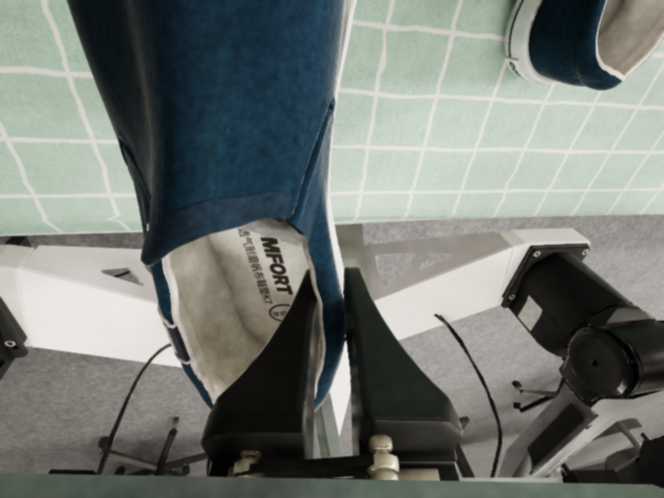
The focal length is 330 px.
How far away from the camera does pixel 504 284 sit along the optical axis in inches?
16.42

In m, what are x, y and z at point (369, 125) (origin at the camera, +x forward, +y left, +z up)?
(0.250, -0.028, 0.092)

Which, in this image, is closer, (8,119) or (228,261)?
(228,261)

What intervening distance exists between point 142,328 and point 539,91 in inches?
18.37

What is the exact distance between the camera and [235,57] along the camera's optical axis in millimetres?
67

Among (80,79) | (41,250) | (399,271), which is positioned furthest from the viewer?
(399,271)

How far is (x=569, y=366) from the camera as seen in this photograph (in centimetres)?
33.1

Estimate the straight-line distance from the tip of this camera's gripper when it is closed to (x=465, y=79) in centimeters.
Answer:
19.6

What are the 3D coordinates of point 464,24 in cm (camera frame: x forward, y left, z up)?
(22.2, -8.8, 14.9)

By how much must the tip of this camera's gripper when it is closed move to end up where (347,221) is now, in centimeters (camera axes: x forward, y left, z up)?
(16.6, -1.4, 3.9)

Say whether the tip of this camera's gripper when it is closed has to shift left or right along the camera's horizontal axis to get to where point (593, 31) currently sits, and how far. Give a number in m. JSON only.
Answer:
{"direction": "right", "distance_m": 0.133}

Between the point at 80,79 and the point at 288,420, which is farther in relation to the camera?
the point at 80,79

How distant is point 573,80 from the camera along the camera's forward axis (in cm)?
19.9

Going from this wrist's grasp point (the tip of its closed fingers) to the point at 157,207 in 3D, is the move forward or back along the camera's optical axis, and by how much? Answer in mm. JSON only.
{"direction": "back", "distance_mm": 75}

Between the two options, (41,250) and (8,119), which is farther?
(41,250)

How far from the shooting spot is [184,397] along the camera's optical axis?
5.535 ft

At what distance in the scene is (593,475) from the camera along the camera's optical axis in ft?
0.270

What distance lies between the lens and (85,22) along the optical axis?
86mm

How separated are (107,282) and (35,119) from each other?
0.188 metres

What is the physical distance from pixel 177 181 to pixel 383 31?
0.205m

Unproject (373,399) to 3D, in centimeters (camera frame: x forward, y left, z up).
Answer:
(8.0, -1.0, -3.6)

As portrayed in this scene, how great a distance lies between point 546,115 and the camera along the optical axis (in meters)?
0.274

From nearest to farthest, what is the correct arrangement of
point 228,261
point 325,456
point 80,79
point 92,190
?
point 228,261 → point 80,79 → point 92,190 → point 325,456

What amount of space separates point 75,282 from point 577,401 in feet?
1.704

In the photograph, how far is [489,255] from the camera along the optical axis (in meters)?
0.396

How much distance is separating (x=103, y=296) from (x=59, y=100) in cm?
20.7

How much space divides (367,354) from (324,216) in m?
0.043
